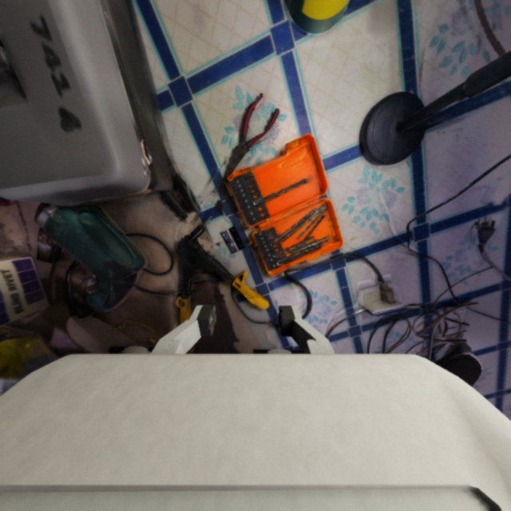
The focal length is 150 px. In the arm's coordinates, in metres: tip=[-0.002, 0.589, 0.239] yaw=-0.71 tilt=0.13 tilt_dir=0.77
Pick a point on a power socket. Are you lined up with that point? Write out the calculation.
Power socket: pixel (366, 297)
Where the gripper would land: (251, 245)
Gap right in the picture ≈ 0.320 m
Gap up in the picture ≈ -0.144 m
Picture right, in the arm's axes = (cos(yaw), sin(yaw)) = (cos(-0.71), sin(-0.71)) = (0.758, -0.652)
Picture up, in the arm's axes = (-sin(yaw), cos(yaw)) = (0.652, 0.758)
Move = gap right · picture right + gap up · picture up = 0.320 · (0.758, -0.652) + (-0.144) · (0.652, 0.758) = (0.149, -0.318) m
Target = tip + move = (-0.002, 0.589) + (0.149, -0.318) = (0.147, 0.271) m
Length of the move = √(0.149² + (-0.318)²) = 0.351 m
Lined up (within 0.02 m)? 0.351 ≥ 0.02, so no
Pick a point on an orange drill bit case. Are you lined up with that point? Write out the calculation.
Orange drill bit case: pixel (294, 160)
Where the gripper would land: (251, 245)
Gap right in the picture ≈ 0.100 m
Gap up in the picture ≈ 0.198 m
Picture right, in the arm's axes = (cos(yaw), sin(yaw)) = (cos(-0.71), sin(-0.71)) = (0.758, -0.652)
Picture up, in the arm's axes = (-sin(yaw), cos(yaw)) = (0.652, 0.758)
Move = gap right · picture right + gap up · picture up = 0.100 · (0.758, -0.652) + 0.198 · (0.652, 0.758) = (0.205, 0.085) m
Target = tip + move = (-0.002, 0.589) + (0.205, 0.085) = (0.203, 0.674) m
Length of the move = √(0.205² + 0.085²) = 0.222 m
Lined up (within 0.02 m)? 0.222 ≥ 0.02, so no
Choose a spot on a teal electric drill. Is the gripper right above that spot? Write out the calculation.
Teal electric drill: pixel (86, 232)
Where the gripper would land: (251, 245)
Gap right in the picture ≈ -0.334 m
Gap up in the picture ≈ 0.044 m
Picture right, in the arm's axes = (cos(yaw), sin(yaw)) = (cos(-0.71), sin(-0.71)) = (0.758, -0.652)
Picture up, in the arm's axes = (-sin(yaw), cos(yaw)) = (0.652, 0.758)
Move = gap right · picture right + gap up · picture up = -0.334 · (0.758, -0.652) + 0.044 · (0.652, 0.758) = (-0.224, 0.251) m
Target = tip + move = (-0.002, 0.589) + (-0.224, 0.251) = (-0.226, 0.840) m
Length of the move = √((-0.224)² + 0.251²) = 0.336 m
Lined up (within 0.02 m)? 0.336 ≥ 0.02, so no
